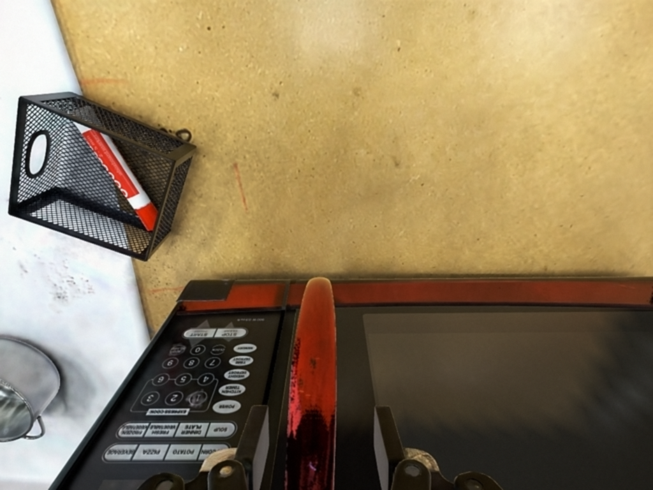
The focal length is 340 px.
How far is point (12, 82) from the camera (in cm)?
29.8
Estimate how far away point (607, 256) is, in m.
0.367
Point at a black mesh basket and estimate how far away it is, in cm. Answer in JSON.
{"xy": [156, 236], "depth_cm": 30.7}
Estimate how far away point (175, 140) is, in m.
0.308
